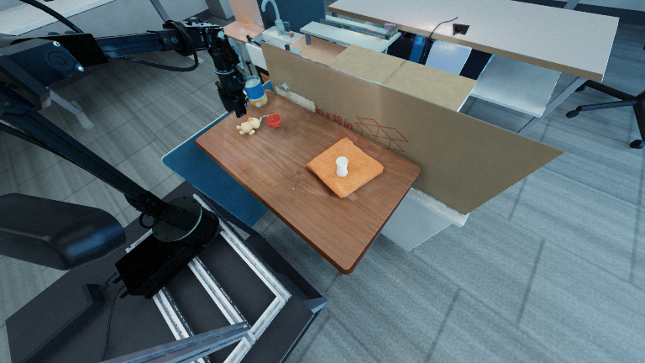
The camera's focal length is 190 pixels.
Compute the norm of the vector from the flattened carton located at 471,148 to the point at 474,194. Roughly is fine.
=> 14 cm
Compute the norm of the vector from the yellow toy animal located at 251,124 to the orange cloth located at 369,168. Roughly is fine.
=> 40 cm
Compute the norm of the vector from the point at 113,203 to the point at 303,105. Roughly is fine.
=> 168 cm
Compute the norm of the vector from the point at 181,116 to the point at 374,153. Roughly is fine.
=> 206 cm
